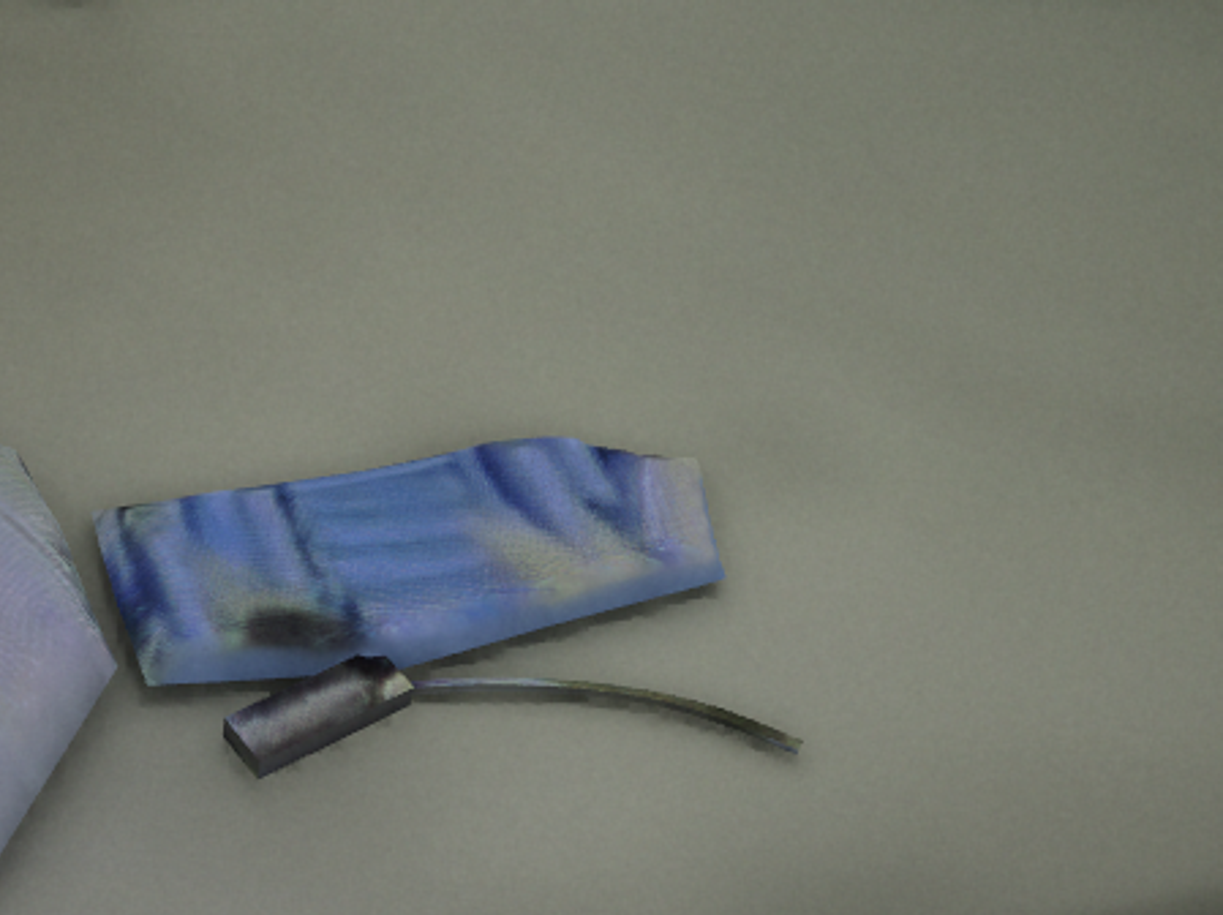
> length the blue cloth at 249,597 please
(in inches)
9 inches
> Say the depth of the blue cloth at 249,597. (in inches)
29 inches
